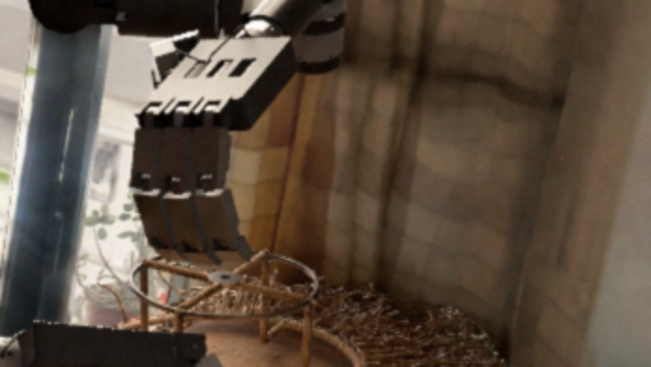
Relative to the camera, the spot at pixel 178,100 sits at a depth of 1.52m.
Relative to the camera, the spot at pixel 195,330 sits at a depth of 1.86m.
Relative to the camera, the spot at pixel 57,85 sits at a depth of 2.18m.
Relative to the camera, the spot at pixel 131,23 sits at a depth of 1.75m.
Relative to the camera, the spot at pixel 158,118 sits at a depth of 1.51m.
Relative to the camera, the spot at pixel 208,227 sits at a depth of 1.51m.
